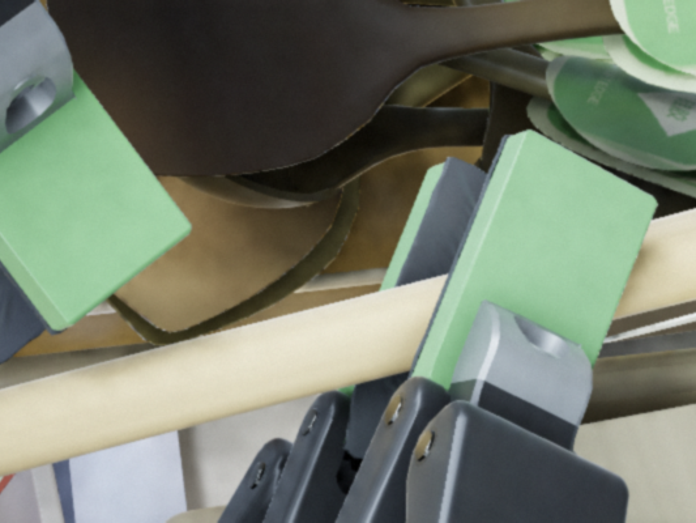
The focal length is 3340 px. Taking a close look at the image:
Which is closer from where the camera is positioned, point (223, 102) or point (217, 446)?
point (223, 102)

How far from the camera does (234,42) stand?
3.648 ft

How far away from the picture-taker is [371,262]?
1.17 metres

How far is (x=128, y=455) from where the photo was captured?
3.792ft

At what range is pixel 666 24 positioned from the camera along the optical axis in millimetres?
1117

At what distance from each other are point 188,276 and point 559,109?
0.14 metres

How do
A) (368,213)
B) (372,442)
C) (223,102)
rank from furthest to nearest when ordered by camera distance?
(368,213) → (223,102) → (372,442)

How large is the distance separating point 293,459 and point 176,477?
0.65 metres

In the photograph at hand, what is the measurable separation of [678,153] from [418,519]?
68.7 cm

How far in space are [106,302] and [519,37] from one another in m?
0.17

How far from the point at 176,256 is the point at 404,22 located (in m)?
0.11

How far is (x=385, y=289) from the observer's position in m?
0.50

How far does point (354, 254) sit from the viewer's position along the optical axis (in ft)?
3.83

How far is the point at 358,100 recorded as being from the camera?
1.10 m

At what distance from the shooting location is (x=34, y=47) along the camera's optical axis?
0.44 meters

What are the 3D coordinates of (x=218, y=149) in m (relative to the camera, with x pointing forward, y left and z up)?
(1.090, 0.042, 0.036)

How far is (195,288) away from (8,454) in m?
0.67

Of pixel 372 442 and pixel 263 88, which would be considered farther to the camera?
pixel 263 88

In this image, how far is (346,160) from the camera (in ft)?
3.74

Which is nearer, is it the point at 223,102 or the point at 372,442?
the point at 372,442

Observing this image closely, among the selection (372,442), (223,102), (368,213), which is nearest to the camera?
(372,442)

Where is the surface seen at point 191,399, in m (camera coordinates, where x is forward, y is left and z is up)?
(0.461, 0.022, -0.019)

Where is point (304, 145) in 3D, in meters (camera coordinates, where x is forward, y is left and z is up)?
(1.095, 0.014, 0.038)
